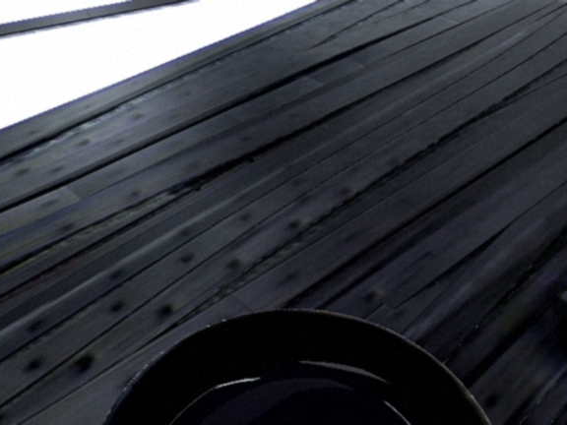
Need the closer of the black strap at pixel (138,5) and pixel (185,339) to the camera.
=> pixel (185,339)
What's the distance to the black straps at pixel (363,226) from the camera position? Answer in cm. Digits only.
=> 20.6
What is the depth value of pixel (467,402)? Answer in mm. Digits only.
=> 108
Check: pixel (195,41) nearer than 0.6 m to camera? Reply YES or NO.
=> YES
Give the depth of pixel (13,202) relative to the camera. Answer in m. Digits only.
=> 0.213
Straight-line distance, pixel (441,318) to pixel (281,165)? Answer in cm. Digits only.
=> 8.4
